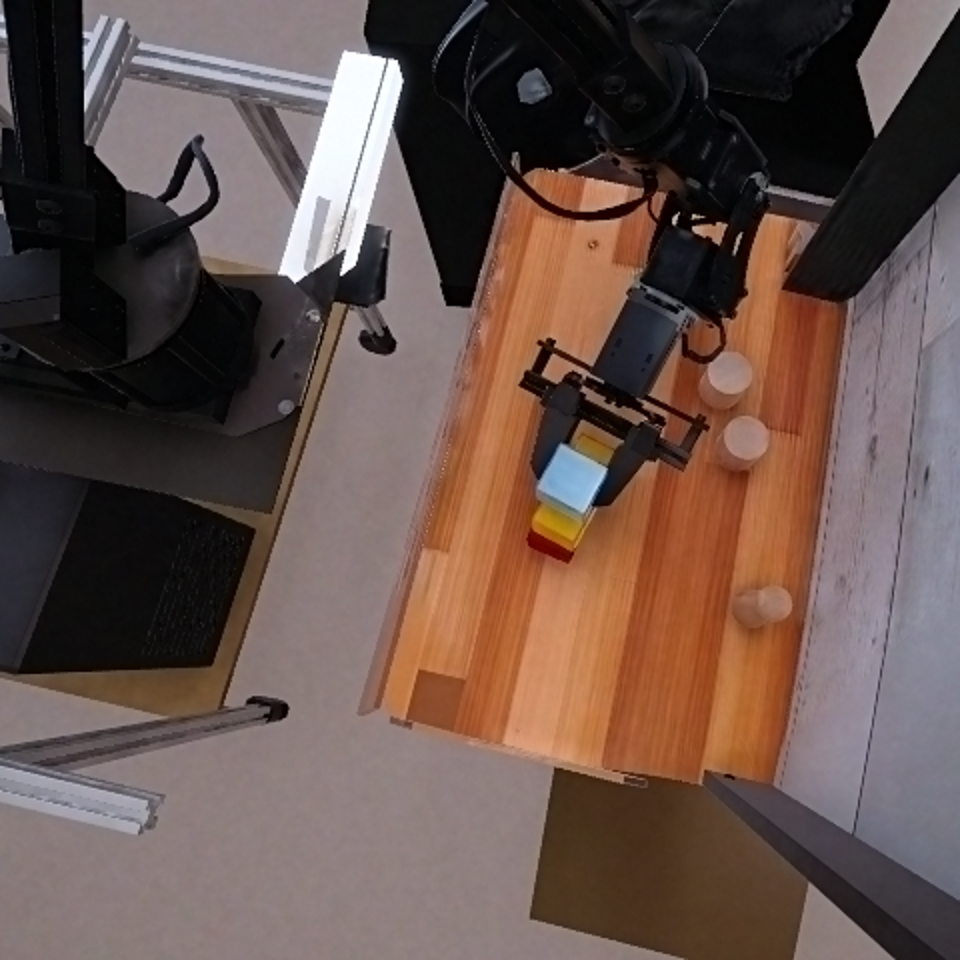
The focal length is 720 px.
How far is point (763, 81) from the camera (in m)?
0.550
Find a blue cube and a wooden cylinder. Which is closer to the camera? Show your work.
Blue cube: at (571, 479), depth ≈ 37.8 cm
Wooden cylinder: at (747, 445), depth ≈ 45.3 cm
Depths: 37.8 < 45.3
Closer: blue cube
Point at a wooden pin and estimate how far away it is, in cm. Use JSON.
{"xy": [761, 603], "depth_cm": 40.5}
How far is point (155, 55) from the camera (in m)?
0.566
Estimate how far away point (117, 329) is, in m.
0.355
